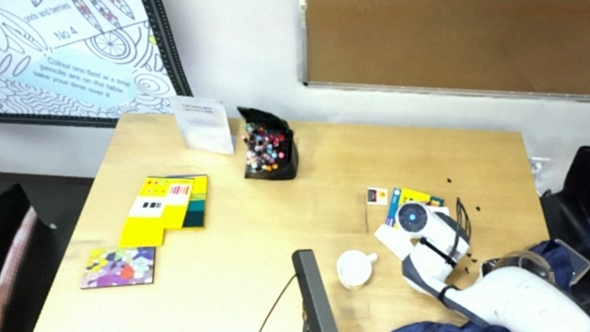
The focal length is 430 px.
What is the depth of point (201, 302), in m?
1.234
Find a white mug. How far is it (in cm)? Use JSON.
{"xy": [349, 273], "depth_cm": 127.1}
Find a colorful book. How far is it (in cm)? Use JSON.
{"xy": [101, 267], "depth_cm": 127.5}
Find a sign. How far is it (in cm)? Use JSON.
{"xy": [193, 116], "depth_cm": 138.9}
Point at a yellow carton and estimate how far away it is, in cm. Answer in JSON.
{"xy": [148, 222], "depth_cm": 134.9}
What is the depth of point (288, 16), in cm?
126.0
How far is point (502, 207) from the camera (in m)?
1.395
